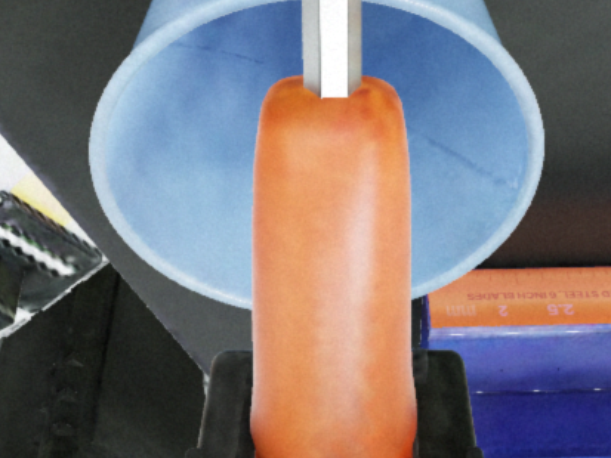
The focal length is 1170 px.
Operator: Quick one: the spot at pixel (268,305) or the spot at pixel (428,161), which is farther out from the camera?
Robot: That's the spot at pixel (428,161).
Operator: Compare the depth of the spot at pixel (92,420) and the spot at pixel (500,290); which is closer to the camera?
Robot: It looks like the spot at pixel (500,290) is nearer.
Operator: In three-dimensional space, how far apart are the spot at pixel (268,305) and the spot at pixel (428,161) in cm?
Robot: I get 17.0 centimeters.
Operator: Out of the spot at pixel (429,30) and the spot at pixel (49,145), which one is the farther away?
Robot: The spot at pixel (49,145) is farther.
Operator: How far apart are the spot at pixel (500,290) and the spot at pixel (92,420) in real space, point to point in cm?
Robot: Roughly 109.7 centimeters in a straight line.
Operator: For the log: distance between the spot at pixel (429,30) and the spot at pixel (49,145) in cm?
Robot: Roughly 16.8 centimeters in a straight line.
